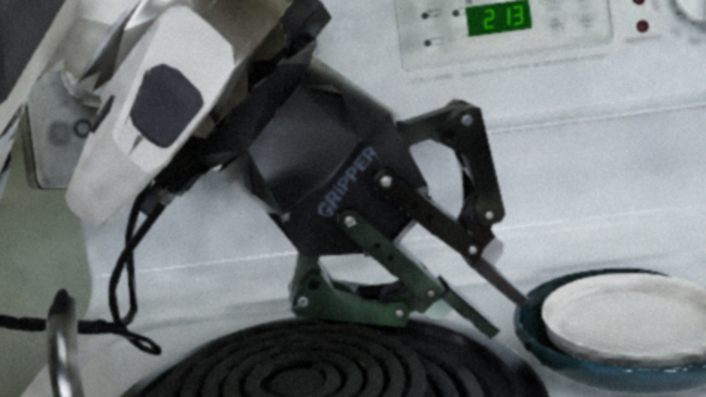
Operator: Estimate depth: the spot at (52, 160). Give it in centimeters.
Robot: 48.5 centimetres or so.
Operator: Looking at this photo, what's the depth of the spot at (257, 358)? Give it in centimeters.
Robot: The depth is 40.6 centimetres.
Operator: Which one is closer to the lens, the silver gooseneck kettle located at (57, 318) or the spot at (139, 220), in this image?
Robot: The silver gooseneck kettle located at (57, 318), by the look of it.
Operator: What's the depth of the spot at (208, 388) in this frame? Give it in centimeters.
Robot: About 37.8 centimetres.
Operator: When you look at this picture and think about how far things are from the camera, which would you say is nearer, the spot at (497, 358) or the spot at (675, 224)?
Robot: The nearer one is the spot at (497, 358).
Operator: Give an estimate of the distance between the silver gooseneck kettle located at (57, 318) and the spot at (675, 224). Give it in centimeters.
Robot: approx 46.8 centimetres
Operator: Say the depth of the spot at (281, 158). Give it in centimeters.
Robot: I'd say 30.9 centimetres.
